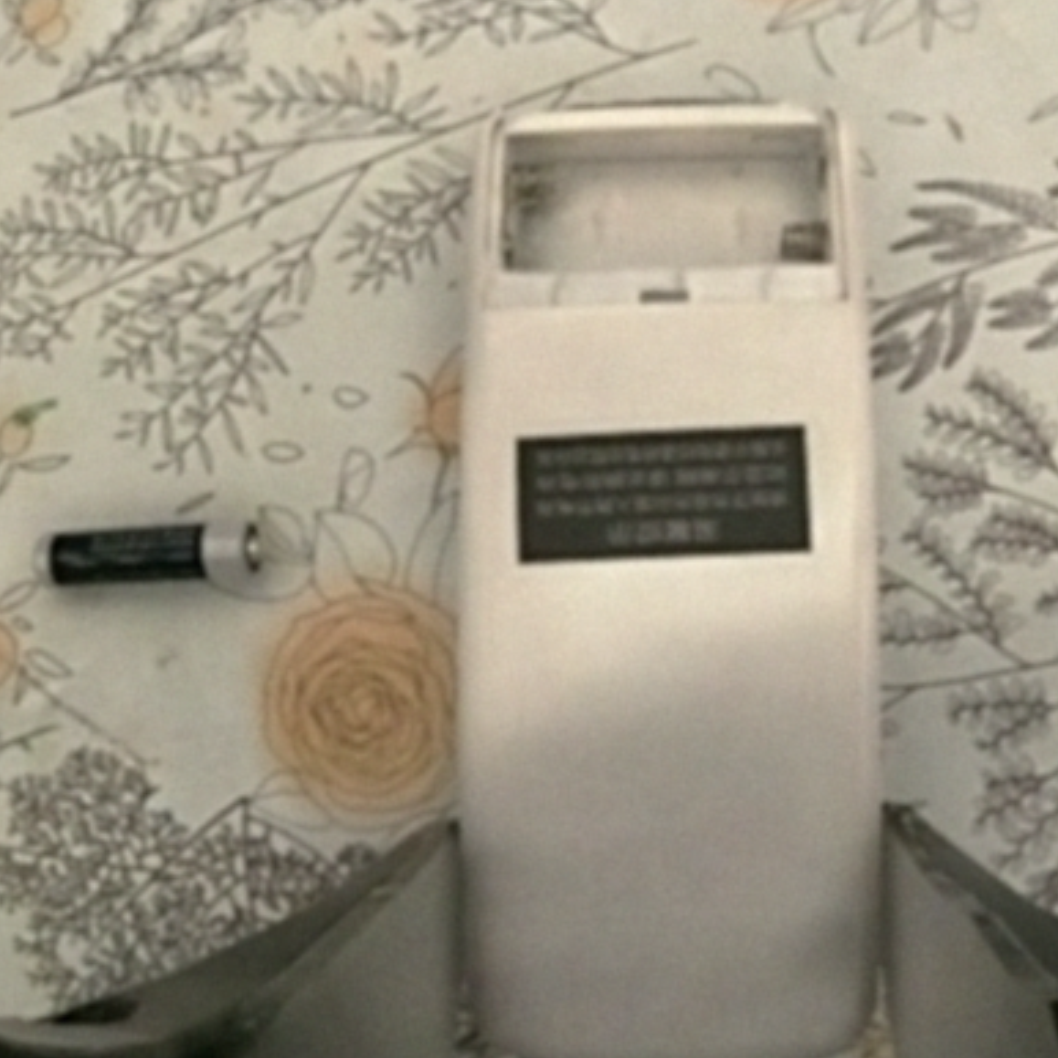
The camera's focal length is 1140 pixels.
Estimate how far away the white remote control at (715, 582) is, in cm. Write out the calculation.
Real size: about 5.3 cm
Endpoints: (457, 582), (877, 582)
Apparent size = 877 - 457 = 420 px
Depth = focal length * real size / apparent size = 1140 * 5.3 / 420 = 14.4 cm
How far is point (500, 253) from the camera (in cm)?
14.8
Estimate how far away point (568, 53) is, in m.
0.19
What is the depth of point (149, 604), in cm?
19.0
